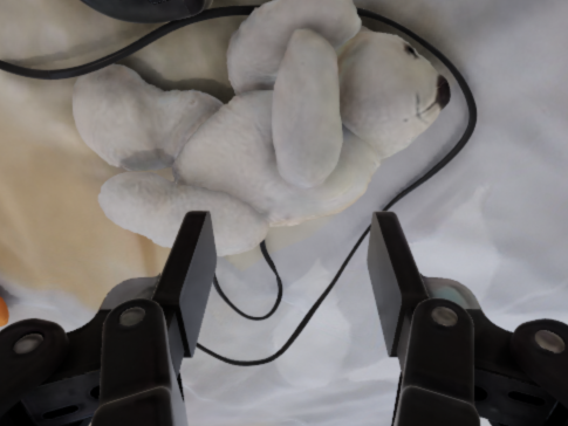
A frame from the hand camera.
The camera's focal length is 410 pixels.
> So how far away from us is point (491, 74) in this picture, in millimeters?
243
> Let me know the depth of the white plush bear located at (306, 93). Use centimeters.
16.1
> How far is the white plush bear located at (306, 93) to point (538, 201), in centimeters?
24.7
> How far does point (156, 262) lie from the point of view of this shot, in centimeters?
32.9
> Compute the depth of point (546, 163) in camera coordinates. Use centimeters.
28.7
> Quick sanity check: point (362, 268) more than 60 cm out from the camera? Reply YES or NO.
NO.
